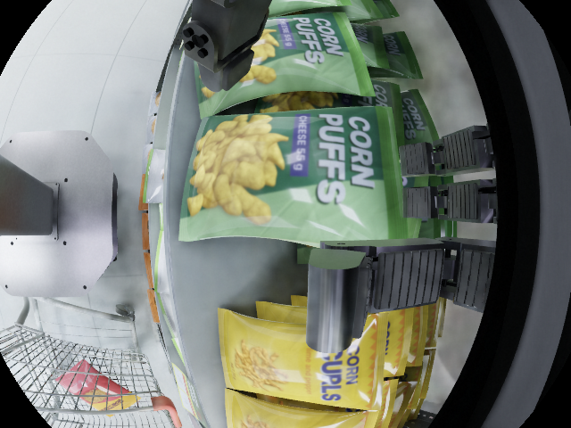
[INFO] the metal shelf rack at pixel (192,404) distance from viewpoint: 22cm
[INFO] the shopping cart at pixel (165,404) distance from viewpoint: 25cm
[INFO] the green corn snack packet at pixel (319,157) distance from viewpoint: 18cm
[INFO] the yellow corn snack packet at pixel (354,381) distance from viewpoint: 17cm
